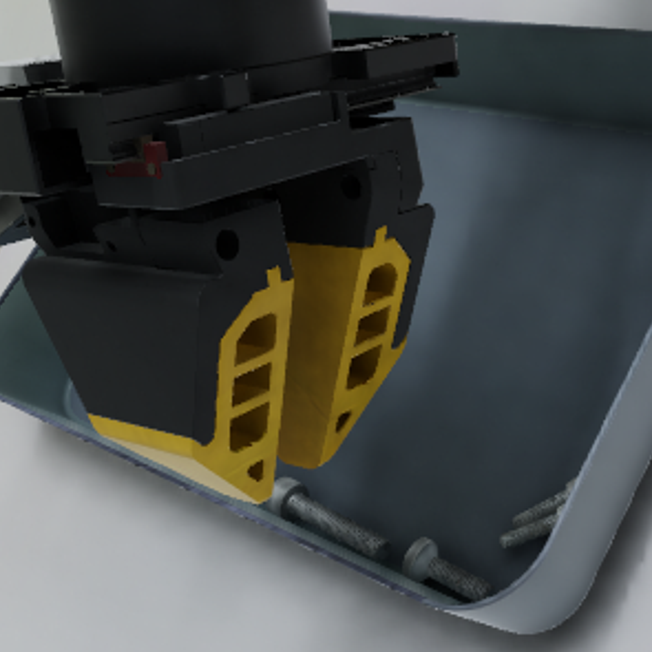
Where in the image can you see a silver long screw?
(290, 496)

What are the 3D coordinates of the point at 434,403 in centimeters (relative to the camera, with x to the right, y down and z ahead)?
(3.5, 2.5, 37.1)

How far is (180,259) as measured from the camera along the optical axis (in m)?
0.23

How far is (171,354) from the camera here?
23.6 centimetres

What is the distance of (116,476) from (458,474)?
0.15 meters

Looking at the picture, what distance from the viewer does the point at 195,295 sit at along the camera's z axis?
226mm

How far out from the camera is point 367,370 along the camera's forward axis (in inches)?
11.27

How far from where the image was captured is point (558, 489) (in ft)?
1.08

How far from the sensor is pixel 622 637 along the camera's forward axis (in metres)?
0.30

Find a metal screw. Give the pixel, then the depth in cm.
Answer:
[423, 564], 33.1 cm

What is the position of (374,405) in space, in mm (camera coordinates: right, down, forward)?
(16, 26, 385)

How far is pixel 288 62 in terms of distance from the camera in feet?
0.78

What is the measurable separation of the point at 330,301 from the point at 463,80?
18.2cm

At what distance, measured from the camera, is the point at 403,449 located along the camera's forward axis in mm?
369
